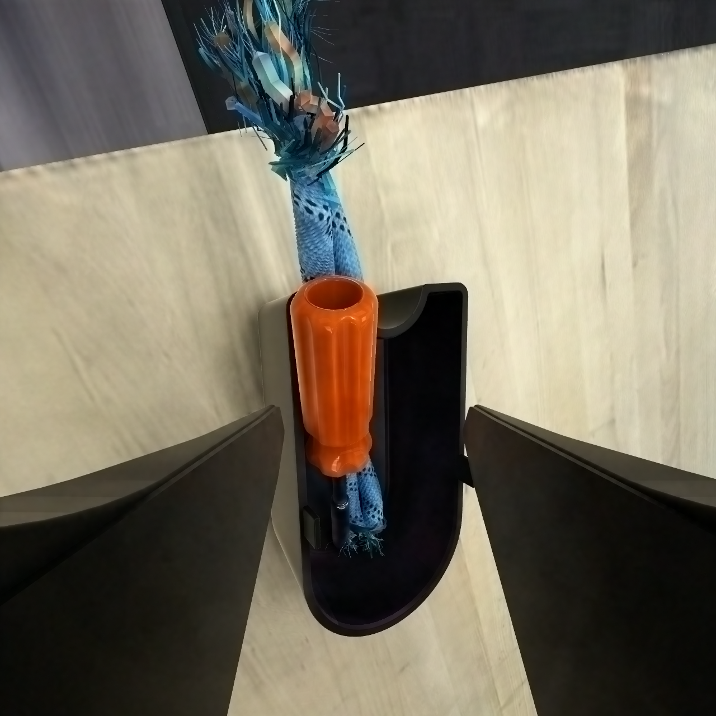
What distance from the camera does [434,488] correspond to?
0.806 ft

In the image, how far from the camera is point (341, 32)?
1085 mm

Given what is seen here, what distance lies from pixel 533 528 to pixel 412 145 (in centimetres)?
23.3

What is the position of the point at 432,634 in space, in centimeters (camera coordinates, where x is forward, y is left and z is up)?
(33.3, -5.7, -21.4)

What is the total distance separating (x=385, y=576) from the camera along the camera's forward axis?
24.6 cm

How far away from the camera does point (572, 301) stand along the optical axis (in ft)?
1.164

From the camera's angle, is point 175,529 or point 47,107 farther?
point 47,107

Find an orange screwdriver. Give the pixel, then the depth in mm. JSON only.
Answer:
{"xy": [339, 303], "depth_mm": 152}

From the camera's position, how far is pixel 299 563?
0.191 m

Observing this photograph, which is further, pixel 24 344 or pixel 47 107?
pixel 47 107

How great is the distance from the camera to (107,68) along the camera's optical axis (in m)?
0.853

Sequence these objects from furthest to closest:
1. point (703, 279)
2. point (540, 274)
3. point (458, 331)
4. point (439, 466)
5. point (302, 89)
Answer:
point (703, 279) → point (540, 274) → point (439, 466) → point (458, 331) → point (302, 89)

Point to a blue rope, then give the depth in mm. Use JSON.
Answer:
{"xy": [287, 48], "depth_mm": 132}

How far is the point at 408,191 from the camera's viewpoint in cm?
25.3

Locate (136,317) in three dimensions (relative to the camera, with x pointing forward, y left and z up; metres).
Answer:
(0.191, 0.098, 0.018)

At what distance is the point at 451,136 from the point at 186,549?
0.274m

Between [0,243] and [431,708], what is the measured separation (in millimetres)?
423

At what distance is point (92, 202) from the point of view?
0.175 meters
